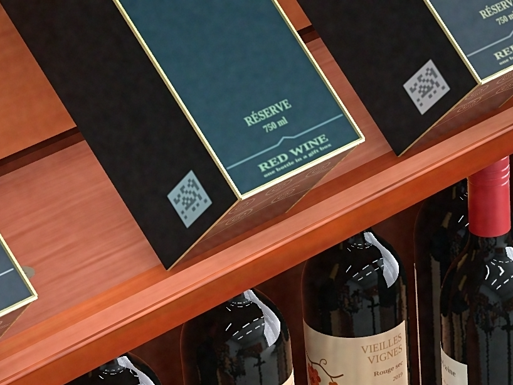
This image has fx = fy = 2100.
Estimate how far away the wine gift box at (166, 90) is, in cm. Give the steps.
Actual size ≈ 13.4 cm
Edges: (86, 141), (287, 16)
Size in the image = √((287 − 86)² + (141 − 16)²) = 237 px
Distance = focal length × actual size ÷ size in the image = 2100 × 13.4 ÷ 237 = 118.7 cm
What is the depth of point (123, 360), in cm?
132.3
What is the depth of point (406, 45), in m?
1.245
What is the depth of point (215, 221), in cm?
113.3
